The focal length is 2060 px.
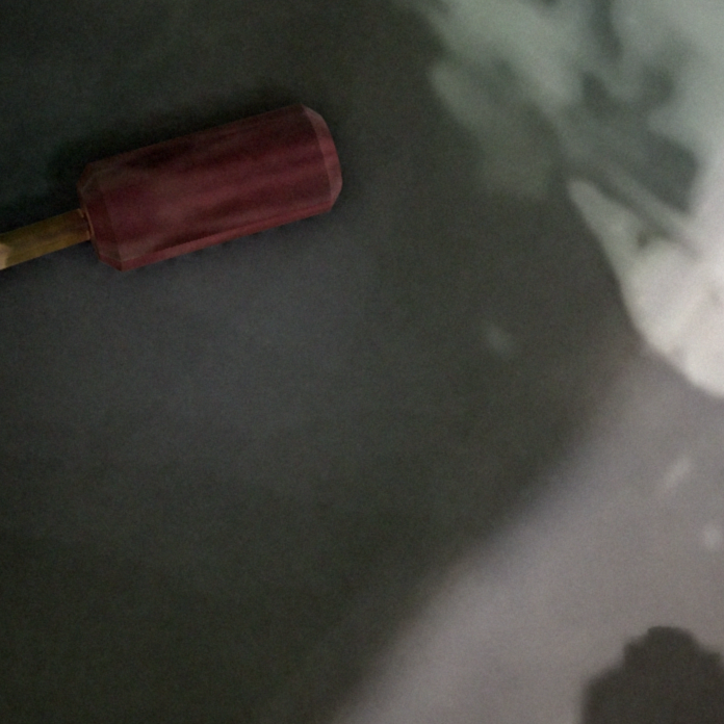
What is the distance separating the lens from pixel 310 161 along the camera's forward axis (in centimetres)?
37.0

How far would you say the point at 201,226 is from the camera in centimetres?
36.9

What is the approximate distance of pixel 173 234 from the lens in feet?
1.208

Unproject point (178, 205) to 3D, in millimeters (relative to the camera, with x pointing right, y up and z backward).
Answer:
(-33, 28, -366)

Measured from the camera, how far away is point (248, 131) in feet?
1.217

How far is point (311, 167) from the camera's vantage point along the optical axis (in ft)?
1.216

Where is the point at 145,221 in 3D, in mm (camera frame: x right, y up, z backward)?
(-38, 25, -365)

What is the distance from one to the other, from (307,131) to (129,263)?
0.040 m

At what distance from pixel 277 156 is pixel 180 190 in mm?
19

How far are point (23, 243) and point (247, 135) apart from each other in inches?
1.75

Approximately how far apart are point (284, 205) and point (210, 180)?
0.048ft

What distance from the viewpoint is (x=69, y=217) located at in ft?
1.213

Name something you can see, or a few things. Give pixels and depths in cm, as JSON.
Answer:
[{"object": "red screwdriver", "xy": [143, 216], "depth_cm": 36.5}]

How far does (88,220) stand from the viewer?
369 mm

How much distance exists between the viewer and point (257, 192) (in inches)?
14.53
